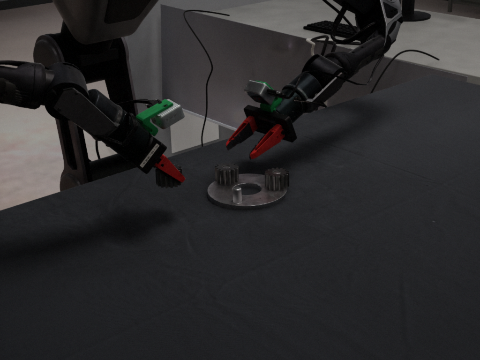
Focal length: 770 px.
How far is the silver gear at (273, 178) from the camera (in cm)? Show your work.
Real size ≈ 4.2 cm
Edges: (264, 178), (289, 178)
Size in the image = 289 - 264 = 25 px
Distance from the camera = focal length · real size / size in the image = 770 · 4.2 / 25 = 129.4 cm
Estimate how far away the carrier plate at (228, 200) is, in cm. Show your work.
Real size ≈ 13.7 cm
Edges: (207, 191), (286, 191)
Size in the image = 286 - 207 = 79 px
Distance from the camera = focal length · real size / size in the image = 770 · 13.7 / 79 = 133.5 cm
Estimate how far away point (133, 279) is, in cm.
108.6
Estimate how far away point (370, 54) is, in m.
1.526
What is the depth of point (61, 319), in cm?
99.7
